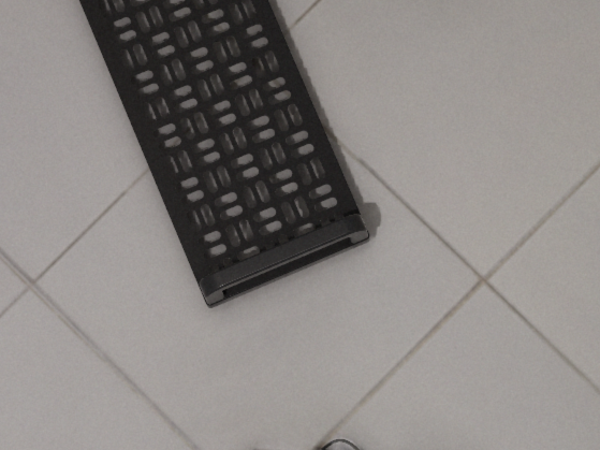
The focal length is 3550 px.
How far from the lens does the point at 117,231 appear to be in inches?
175.53

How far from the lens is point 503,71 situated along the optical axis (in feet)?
14.659

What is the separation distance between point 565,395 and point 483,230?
0.756 feet

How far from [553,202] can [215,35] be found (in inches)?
18.60

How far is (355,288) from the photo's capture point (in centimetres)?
442.6

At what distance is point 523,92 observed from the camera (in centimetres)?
446.1

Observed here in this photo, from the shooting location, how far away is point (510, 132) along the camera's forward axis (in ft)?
14.608

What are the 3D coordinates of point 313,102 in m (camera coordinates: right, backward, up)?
(0.018, -4.475, 0.154)

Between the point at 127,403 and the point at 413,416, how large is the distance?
0.356 meters

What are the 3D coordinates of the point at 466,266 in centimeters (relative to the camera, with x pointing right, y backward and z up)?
(20.7, -442.3, -5.2)

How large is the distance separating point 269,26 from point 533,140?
0.361 m

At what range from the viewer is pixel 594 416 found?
4.378m

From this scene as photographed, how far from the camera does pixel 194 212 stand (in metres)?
4.457

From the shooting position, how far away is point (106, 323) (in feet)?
14.556
